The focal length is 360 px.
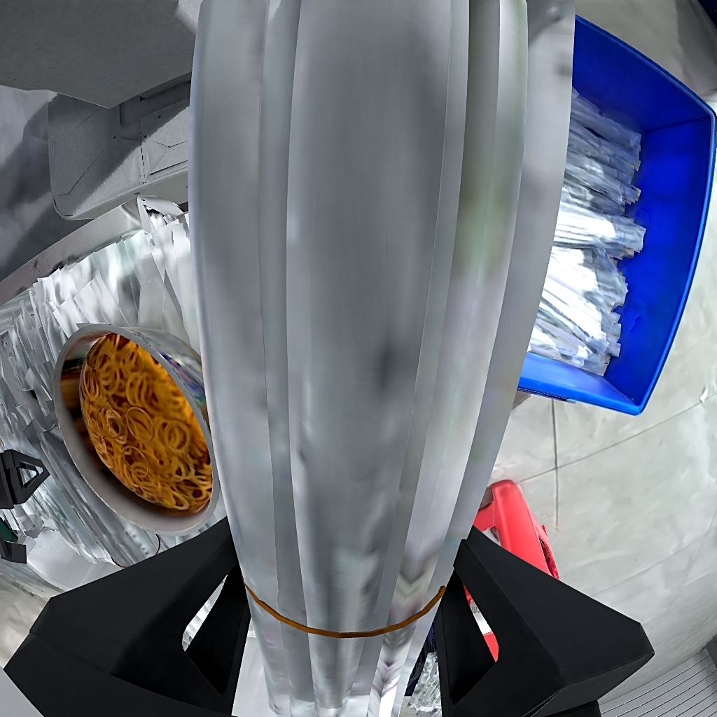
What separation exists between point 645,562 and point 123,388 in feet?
5.458

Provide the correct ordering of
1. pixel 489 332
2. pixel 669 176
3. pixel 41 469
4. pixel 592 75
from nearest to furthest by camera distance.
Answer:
pixel 489 332 < pixel 41 469 < pixel 592 75 < pixel 669 176

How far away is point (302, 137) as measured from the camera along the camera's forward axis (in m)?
0.035

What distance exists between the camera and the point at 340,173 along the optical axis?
0.111 ft

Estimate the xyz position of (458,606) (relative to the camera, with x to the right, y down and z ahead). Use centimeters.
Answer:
(2.8, 6.8, 8.0)

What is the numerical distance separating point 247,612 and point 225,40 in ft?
0.418

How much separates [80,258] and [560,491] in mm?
1026

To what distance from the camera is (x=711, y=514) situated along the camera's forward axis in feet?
2.777

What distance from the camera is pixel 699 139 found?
30.8 centimetres

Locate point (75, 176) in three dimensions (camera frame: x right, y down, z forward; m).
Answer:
(-0.398, -0.257, 0.348)

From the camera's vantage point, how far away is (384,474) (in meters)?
0.051

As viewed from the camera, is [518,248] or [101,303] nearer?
[518,248]

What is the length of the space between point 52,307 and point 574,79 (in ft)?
2.480

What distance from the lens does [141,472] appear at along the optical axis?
0.182 m

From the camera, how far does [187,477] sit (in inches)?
7.05

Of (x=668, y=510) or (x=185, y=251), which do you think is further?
(x=668, y=510)

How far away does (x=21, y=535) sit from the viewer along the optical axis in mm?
379
